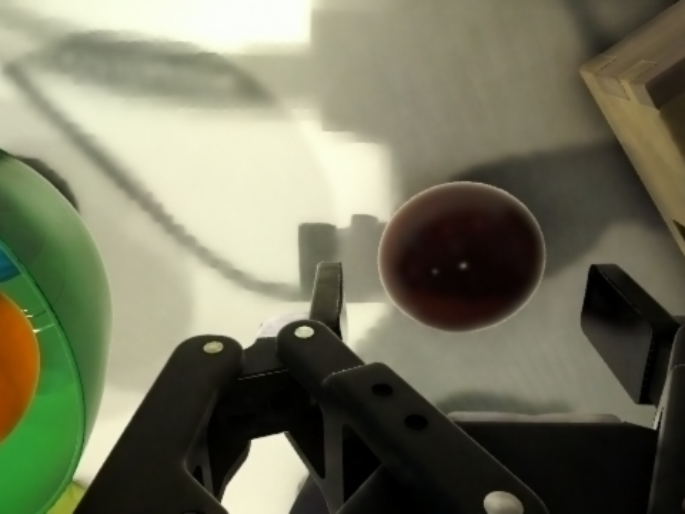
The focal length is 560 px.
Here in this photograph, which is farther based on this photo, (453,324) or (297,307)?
(297,307)

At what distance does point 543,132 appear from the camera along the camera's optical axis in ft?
0.676

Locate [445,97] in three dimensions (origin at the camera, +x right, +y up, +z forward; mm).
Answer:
(37, 58, 203)

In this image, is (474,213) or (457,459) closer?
(457,459)

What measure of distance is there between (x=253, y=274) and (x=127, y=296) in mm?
57

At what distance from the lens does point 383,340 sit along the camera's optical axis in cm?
24.3

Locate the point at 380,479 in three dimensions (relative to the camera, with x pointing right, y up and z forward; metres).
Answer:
(0.006, -0.034, 0.085)

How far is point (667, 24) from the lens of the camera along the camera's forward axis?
0.175m

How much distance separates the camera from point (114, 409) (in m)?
0.265

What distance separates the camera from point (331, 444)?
0.101m

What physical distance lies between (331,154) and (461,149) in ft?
0.160

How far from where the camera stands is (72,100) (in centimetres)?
21.0

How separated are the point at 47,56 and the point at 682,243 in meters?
0.246

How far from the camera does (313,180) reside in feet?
0.713

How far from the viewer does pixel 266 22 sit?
0.643 ft

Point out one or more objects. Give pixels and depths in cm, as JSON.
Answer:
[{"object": "dark plum", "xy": [491, 273], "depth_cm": 17.2}]

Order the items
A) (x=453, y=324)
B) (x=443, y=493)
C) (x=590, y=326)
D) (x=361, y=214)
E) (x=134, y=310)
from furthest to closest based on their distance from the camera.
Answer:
(x=134, y=310)
(x=361, y=214)
(x=453, y=324)
(x=590, y=326)
(x=443, y=493)

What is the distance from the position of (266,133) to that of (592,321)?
0.427 feet
